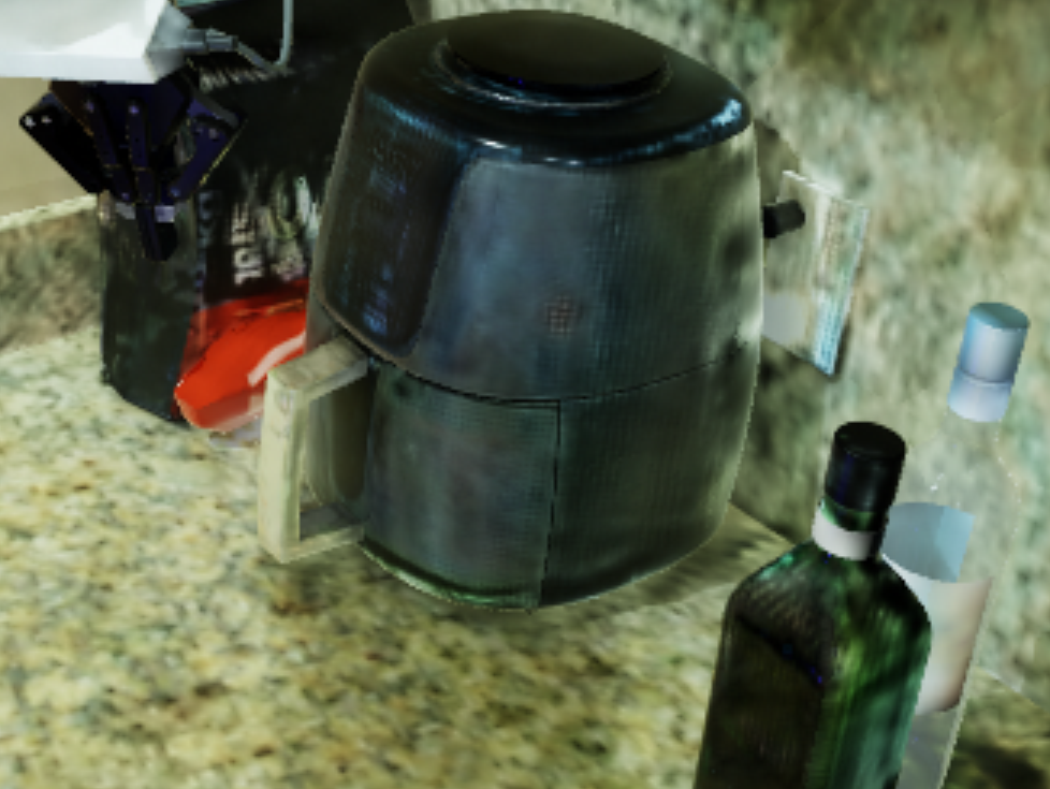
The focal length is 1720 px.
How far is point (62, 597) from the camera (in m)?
1.090
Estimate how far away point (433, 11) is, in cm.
135.9
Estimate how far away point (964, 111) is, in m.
1.005
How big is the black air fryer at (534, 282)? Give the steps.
True size ≈ 37.5 cm
Endpoints: (460, 605), (596, 20)
Apparent size = √((596 - 460)² + (605 - 20)²) = 601 px
